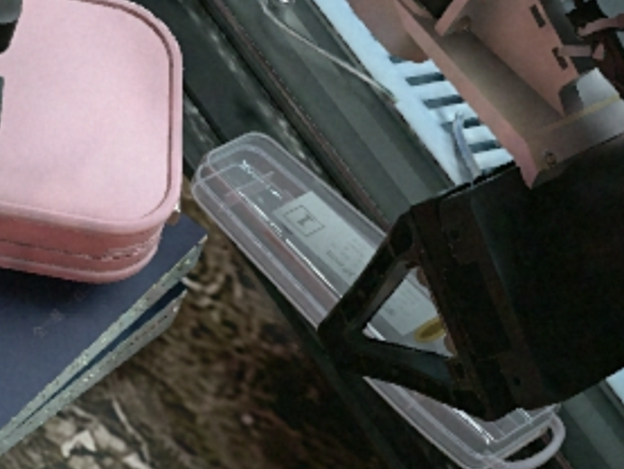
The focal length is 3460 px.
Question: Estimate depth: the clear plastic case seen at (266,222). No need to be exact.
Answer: As far as I can tell, the clear plastic case seen at (266,222) is 106 cm from the camera.

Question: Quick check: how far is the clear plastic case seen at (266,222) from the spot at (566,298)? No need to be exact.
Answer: Between the clear plastic case seen at (266,222) and the spot at (566,298), the distance is 12 cm.

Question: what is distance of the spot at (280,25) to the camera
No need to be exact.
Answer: The distance from the camera to the spot at (280,25) is 116 cm.

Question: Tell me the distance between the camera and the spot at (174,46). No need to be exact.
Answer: The range from the camera to the spot at (174,46) is 101 cm.

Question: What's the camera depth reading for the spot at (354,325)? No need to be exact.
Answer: As far as I can tell, the spot at (354,325) is 104 cm from the camera.

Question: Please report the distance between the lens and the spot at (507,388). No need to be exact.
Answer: The camera's distance to the spot at (507,388) comes out to 100 cm.

